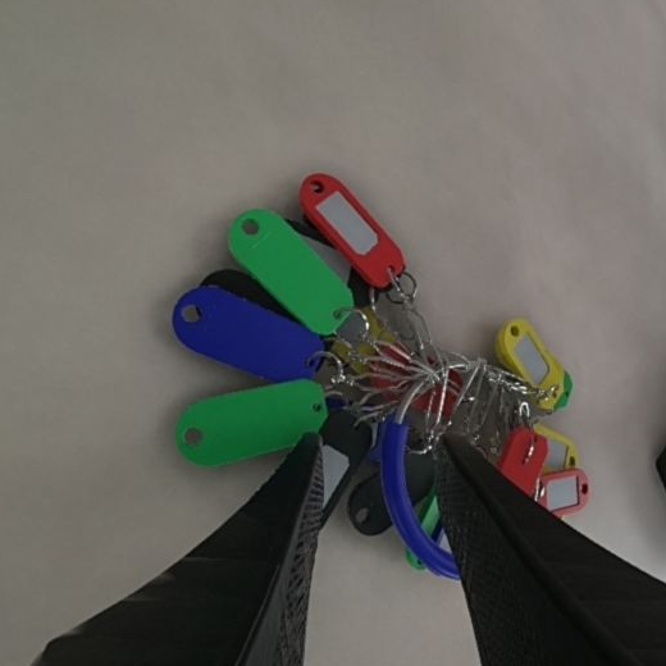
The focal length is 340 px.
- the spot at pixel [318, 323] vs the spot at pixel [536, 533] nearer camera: the spot at pixel [536, 533]
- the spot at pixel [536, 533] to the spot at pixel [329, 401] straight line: 8 centimetres
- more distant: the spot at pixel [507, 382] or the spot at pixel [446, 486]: the spot at pixel [507, 382]
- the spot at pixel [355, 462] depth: 12 centimetres
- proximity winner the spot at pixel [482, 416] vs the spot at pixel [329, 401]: the spot at pixel [329, 401]
